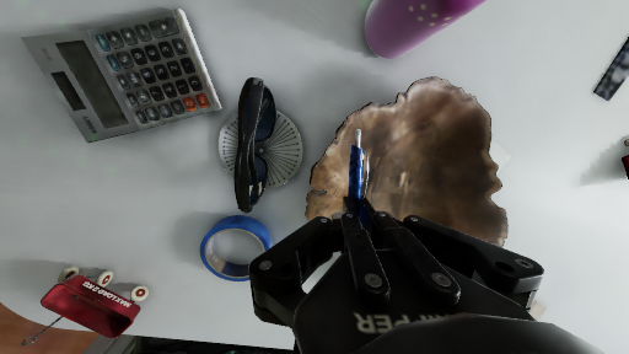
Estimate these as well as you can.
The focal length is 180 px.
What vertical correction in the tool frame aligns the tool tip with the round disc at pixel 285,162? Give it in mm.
up 24
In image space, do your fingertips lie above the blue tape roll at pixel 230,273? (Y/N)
Y
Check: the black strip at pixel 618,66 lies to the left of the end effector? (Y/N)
N
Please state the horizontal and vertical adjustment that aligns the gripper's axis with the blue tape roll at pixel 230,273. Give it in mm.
left 158, down 134
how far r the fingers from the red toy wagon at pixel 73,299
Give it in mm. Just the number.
395
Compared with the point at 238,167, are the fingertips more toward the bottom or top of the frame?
bottom
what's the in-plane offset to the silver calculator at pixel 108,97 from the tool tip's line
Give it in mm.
left 253, up 99
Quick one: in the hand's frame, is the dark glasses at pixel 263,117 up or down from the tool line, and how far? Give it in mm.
up 80
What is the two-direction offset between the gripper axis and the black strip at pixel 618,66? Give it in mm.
right 371, up 146
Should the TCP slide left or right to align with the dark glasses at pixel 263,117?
left
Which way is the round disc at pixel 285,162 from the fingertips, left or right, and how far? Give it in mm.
left 74
